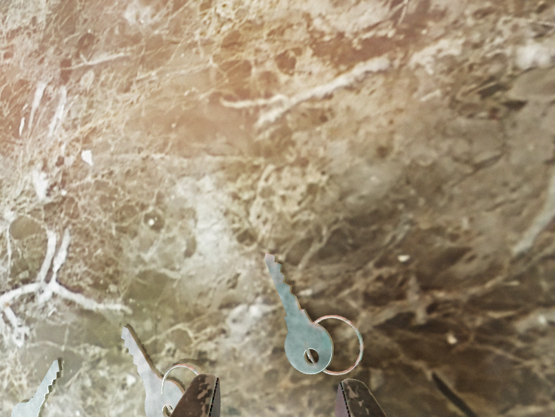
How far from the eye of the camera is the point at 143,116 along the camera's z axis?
17.4 centimetres

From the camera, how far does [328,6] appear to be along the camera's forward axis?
14.9 cm

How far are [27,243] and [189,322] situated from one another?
9.6 centimetres

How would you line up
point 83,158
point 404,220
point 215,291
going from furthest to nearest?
point 83,158 > point 215,291 > point 404,220

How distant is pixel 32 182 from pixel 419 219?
0.173 metres

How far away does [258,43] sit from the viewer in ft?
0.517

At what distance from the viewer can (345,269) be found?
0.440 ft

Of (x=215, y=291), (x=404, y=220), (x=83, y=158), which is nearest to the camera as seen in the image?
(x=404, y=220)

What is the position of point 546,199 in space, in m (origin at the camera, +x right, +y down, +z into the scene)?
(0.072, -0.002, 0.117)

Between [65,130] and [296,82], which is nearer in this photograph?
[296,82]

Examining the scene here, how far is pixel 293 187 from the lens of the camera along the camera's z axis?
14.5 centimetres

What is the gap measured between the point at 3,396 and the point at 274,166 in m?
0.164

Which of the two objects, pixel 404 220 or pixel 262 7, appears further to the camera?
pixel 262 7

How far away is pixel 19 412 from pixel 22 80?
0.157 meters

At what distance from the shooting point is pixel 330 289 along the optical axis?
0.135 m

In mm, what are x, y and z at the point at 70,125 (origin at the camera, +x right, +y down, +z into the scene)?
(-95, -38, 190)

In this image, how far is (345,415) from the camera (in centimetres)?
8.6

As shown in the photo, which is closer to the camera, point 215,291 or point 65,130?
point 215,291

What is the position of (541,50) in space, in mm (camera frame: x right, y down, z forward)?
(73, -43, 122)

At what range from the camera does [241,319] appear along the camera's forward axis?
14.5 cm

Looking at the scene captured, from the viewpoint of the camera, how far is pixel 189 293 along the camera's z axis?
0.155 meters

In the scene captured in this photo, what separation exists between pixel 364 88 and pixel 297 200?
4.2cm
